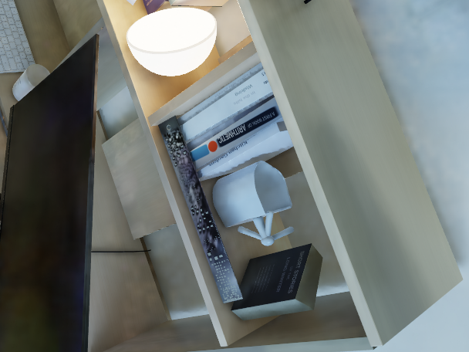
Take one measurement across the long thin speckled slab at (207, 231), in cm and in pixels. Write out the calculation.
Real span ≈ 31.3 cm
Edge pixels: (166, 120), (233, 300)
Apparent span = sqrt((233 - 166)^2 + (300 - 120)^2) = 192 px
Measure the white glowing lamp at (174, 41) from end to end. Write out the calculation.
Real span ≈ 14.1 cm
Edge pixels: (127, 41), (215, 41)
Apparent span = 215 - 127 = 88 px
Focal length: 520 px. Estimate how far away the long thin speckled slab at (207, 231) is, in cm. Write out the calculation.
Depth = focal length * real span / apparent span = 520 * 31.3 / 192 = 84.8 cm
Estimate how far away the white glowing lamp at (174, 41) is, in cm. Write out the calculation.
Depth = focal length * real span / apparent span = 520 * 14.1 / 88 = 83.3 cm
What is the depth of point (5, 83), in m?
1.256
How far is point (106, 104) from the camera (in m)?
1.395
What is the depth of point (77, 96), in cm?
86.0
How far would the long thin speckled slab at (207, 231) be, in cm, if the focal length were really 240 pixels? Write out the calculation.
Depth = focal length * real span / apparent span = 240 * 31.3 / 192 = 39.1 cm
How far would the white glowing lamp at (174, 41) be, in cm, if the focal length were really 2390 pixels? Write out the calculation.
Depth = focal length * real span / apparent span = 2390 * 14.1 / 88 = 382.9 cm
